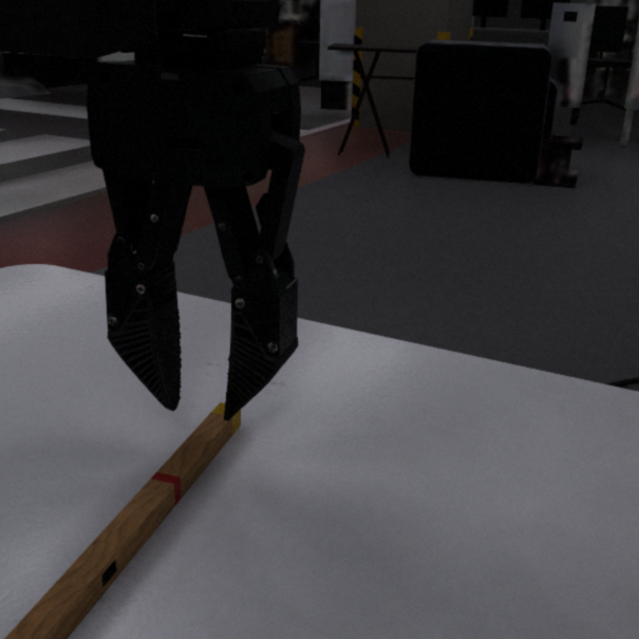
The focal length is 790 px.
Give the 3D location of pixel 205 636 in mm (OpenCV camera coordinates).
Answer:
(-44, 122, 300)

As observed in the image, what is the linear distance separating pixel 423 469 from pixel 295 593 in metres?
0.115

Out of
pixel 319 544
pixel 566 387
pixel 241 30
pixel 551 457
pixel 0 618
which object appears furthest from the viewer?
pixel 566 387

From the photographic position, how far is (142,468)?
0.406 meters

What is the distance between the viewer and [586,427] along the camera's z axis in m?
0.459

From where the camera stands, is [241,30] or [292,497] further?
[292,497]

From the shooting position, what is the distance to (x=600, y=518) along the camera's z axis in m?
0.377

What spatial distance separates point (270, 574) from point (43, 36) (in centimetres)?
22.4

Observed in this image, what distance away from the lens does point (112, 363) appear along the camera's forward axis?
519 mm

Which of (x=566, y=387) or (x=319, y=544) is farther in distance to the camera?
(x=566, y=387)

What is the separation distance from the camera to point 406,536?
1.181ft

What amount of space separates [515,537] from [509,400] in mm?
139

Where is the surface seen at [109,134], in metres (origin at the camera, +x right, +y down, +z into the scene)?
(-0.090, -0.080, 0.344)

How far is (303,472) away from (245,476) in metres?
0.030

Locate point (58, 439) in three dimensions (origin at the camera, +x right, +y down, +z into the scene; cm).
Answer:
(-14.1, 6.5, 43.0)

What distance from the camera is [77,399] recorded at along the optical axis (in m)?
0.472

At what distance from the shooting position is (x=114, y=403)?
1.538 ft

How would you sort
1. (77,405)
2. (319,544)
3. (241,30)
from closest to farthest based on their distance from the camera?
(241,30)
(319,544)
(77,405)

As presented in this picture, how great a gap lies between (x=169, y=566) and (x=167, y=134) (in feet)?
0.604

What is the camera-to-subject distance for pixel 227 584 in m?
0.327

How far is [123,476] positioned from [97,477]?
0.012m

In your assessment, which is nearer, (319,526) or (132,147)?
(132,147)

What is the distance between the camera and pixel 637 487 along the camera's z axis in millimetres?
402
